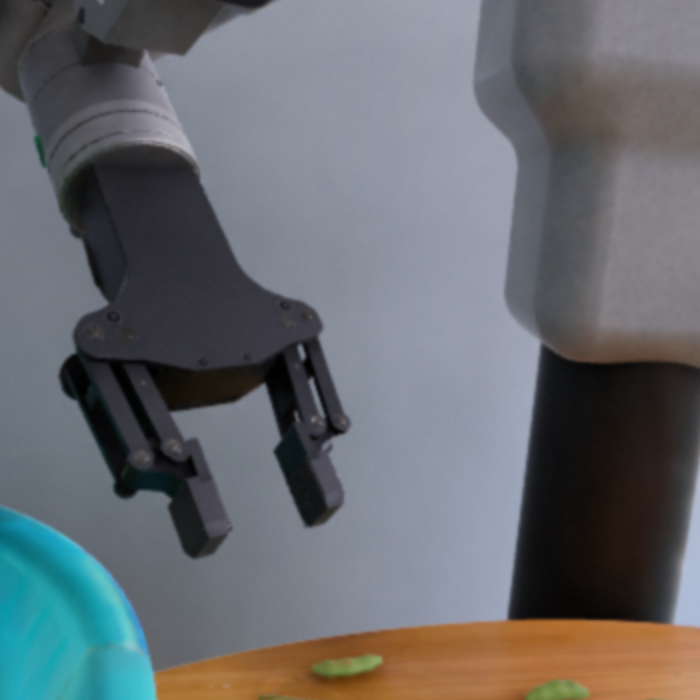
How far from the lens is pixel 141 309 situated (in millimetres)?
250

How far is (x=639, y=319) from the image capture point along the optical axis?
493 millimetres

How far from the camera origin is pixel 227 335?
0.851 ft

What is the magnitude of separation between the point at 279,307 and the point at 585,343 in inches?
11.43

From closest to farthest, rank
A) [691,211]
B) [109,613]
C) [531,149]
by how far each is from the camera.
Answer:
[109,613] < [691,211] < [531,149]

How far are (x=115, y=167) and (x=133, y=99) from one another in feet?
0.103

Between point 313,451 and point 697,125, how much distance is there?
1.158ft

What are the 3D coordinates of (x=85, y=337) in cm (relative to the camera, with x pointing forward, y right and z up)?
(23.3, -8.1, 0.5)

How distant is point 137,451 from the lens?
8.72 inches

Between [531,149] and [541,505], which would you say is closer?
[531,149]

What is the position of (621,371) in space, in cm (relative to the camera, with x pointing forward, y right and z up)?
(52.3, 19.0, -1.4)

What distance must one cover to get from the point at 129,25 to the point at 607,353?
1.227 feet

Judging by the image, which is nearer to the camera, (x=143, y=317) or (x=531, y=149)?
(x=143, y=317)

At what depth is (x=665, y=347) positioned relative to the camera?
0.503 m

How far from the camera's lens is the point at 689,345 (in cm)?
50.2

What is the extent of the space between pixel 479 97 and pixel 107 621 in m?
0.466

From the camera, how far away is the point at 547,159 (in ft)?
1.656

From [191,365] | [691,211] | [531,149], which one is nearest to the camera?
[191,365]

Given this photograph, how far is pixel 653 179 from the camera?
1.545 feet

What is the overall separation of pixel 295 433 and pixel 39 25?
0.219 meters

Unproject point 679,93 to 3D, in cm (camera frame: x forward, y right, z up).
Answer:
(44.4, 20.1, 15.8)

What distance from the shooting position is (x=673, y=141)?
462mm

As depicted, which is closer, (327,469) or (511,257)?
(327,469)
